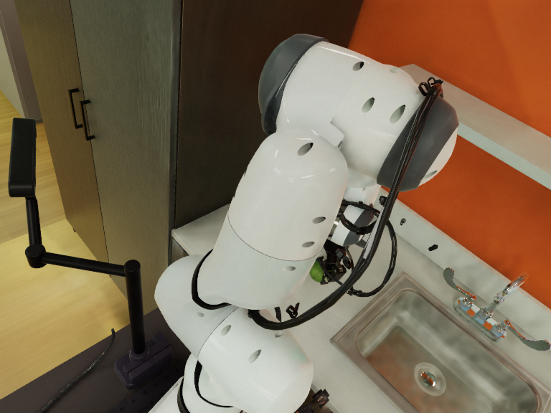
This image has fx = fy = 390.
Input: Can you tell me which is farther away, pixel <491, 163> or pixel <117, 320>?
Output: Pixel <117, 320>
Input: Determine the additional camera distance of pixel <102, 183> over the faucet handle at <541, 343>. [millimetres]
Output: Around 400 millimetres
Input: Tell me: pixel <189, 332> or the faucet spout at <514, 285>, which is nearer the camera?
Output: Pixel <189, 332>
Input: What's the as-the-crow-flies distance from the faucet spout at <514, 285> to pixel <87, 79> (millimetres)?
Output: Around 1249 millimetres
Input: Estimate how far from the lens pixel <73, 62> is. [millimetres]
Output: Around 1156 millimetres
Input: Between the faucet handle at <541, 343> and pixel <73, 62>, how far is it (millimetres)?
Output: Around 1489 millimetres
